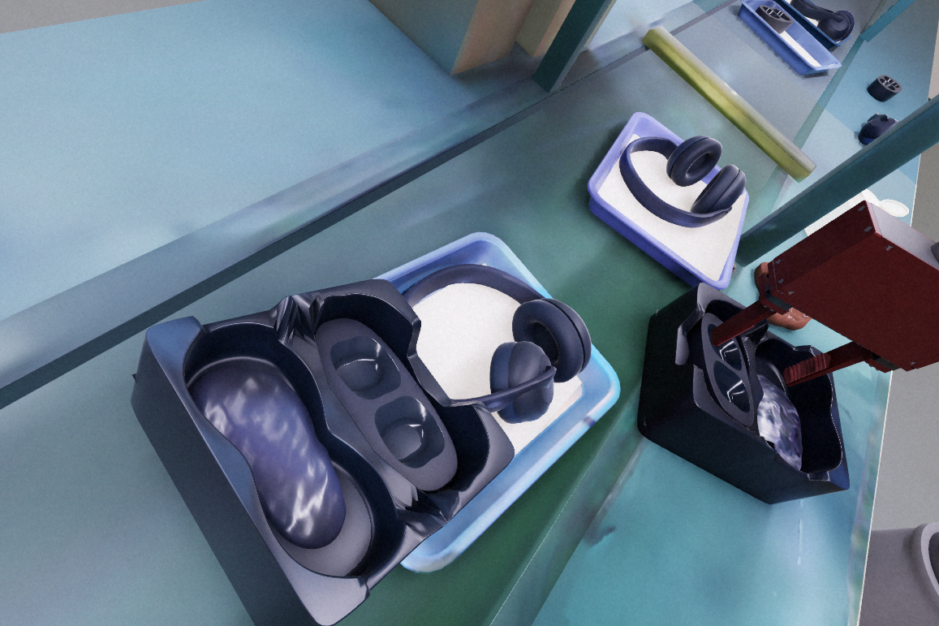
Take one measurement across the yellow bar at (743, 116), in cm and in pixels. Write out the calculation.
True size ~ 48.4 cm
Edges: (648, 30), (809, 175)
Size in the image = sqrt((809 - 648)**2 + (175 - 30)**2) = 217 px
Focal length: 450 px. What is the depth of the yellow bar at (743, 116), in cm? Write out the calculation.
Distance from the camera = focal length * true size / size in the image = 450 * 48.4 / 217 = 100.4 cm
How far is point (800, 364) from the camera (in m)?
0.496
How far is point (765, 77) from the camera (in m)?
1.230
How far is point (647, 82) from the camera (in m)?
0.968
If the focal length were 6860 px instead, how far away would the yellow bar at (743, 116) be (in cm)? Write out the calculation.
Distance from the camera = focal length * true size / size in the image = 6860 * 48.4 / 217 = 1530.1 cm
